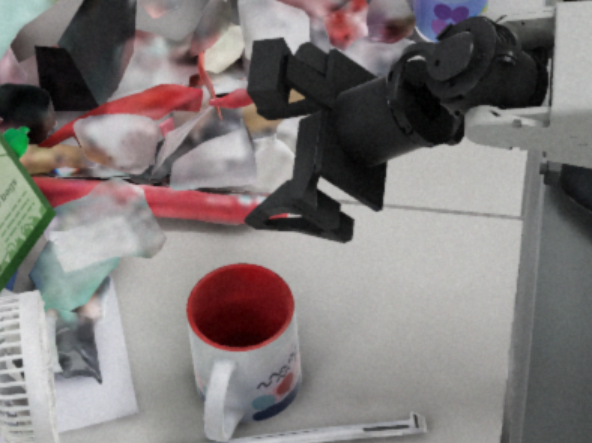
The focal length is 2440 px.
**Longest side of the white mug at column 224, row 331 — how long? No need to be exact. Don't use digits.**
Twelve centimetres.

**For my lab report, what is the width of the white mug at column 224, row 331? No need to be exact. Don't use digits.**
Eight centimetres.

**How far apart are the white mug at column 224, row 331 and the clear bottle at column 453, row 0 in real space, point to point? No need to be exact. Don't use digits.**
Thirty-six centimetres.

